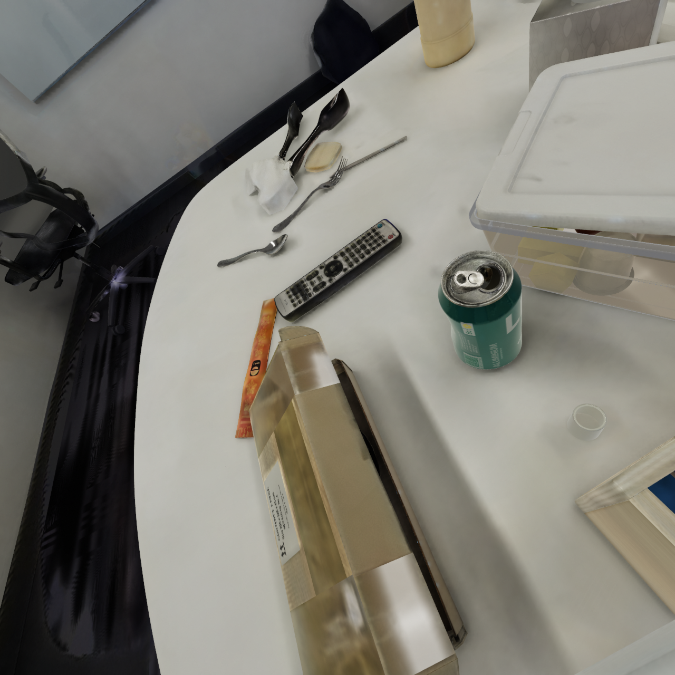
Operator: Which is the far one, the cardboard box near (x=306, y=406) or the beige water bottle? Reply in plain English.
Robot: The beige water bottle sits farther back.
Operator: What is the true length of the black remote control, not its size in pixels in millimeters? Reply in plain English.
Robot: Around 204 mm, longest side.
Operator: Give the depth of the green soda can relative to the camera. (in millimeters) Reply in plain English.
Robot: That's 271 mm.
Operator: To pick up the green soda can, how wide is it across in millimeters? Reply in plain English.
Robot: Just about 64 mm.
